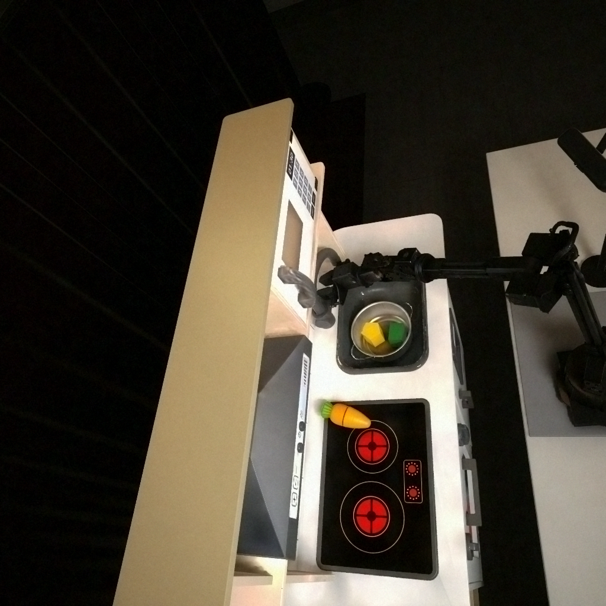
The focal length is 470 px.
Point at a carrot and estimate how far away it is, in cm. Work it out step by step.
Location: (355, 419)
Edge pixels: (343, 416), (370, 420)
Apparent span = √((370 − 343)² + (420 − 416)²) = 27 px
Physical span ≈ 4.8 cm
Distance from the camera = focal length × physical span / apparent span = 470 × 4.8 / 27 = 83.6 cm
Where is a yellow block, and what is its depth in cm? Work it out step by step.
Location: (375, 338)
Edge pixels: (366, 322), (379, 344)
Apparent span = √((379 − 366)² + (344 − 322)²) = 26 px
Physical span ≈ 5.4 cm
Distance from the camera = focal length × physical span / apparent span = 470 × 5.4 / 26 = 97.6 cm
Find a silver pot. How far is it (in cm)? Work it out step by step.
Location: (383, 350)
Edge pixels: (351, 330), (412, 332)
Apparent span = √((412 − 351)² + (332 − 330)²) = 61 px
Physical span ≈ 12.4 cm
Distance from the camera = focal length × physical span / apparent span = 470 × 12.4 / 61 = 95.5 cm
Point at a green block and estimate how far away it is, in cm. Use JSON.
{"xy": [399, 332], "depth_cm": 93.2}
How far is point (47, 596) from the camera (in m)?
1.139
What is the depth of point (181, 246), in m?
1.853
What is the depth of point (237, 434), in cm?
48.8
